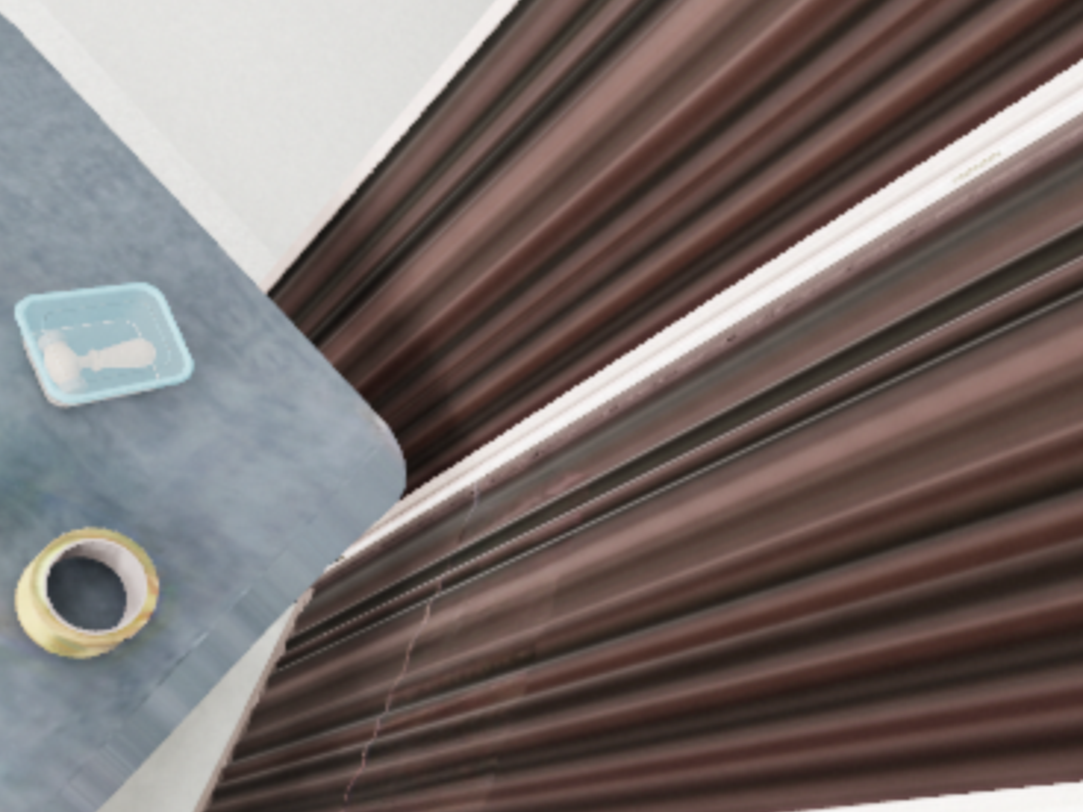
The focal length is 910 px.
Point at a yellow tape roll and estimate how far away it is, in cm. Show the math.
Location: (66, 545)
Endpoints: (88, 529), (88, 656)
Apparent size = 656 − 529 = 127 px
Actual size ≈ 12.3 cm
Distance from the camera = focal length × actual size / apparent size = 910 × 12.3 / 127 = 88.1 cm
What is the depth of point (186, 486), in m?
1.049
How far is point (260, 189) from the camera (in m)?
2.258
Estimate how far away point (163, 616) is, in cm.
98.0
